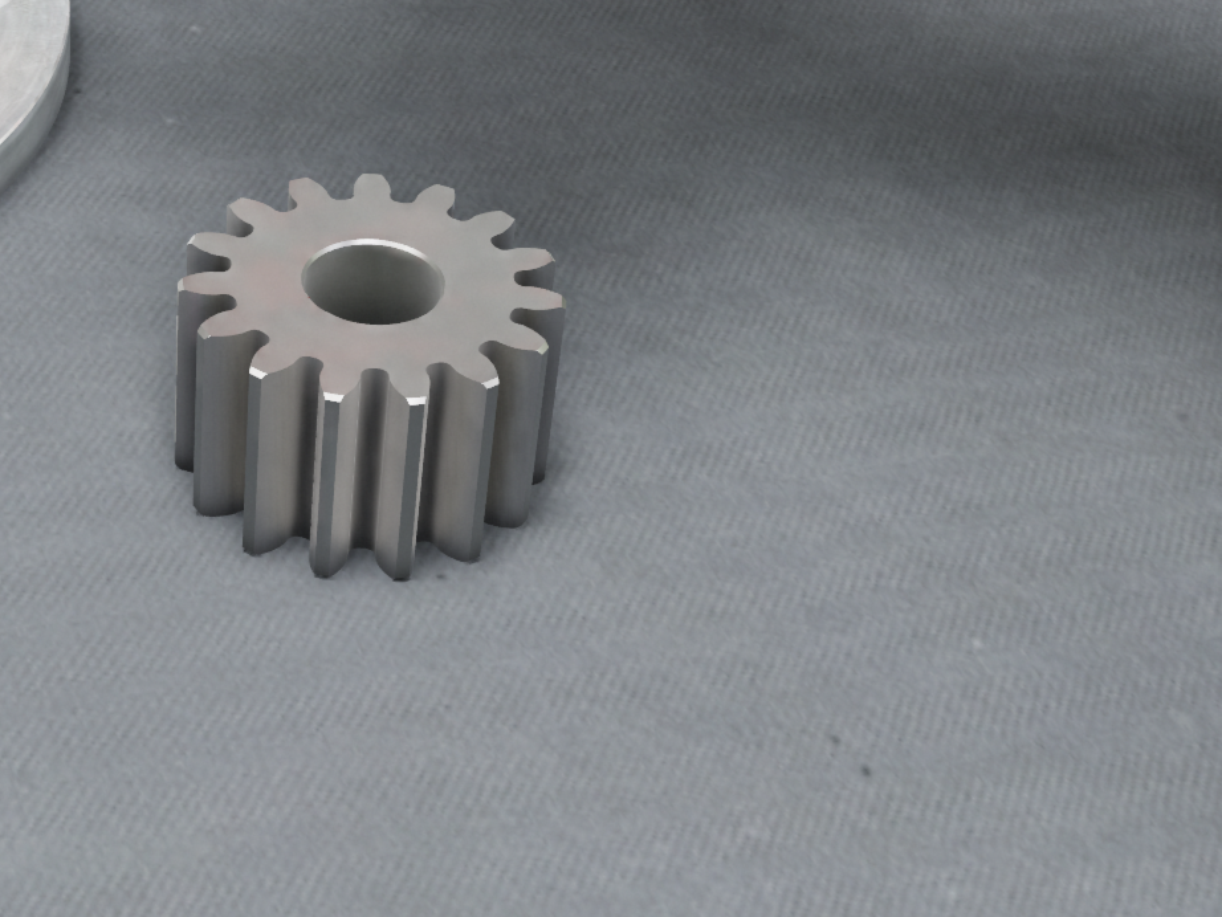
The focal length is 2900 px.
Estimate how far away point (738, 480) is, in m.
0.338
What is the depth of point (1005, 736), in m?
0.309
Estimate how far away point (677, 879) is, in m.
0.289
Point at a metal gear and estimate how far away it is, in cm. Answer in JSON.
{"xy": [361, 334], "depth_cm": 31.0}
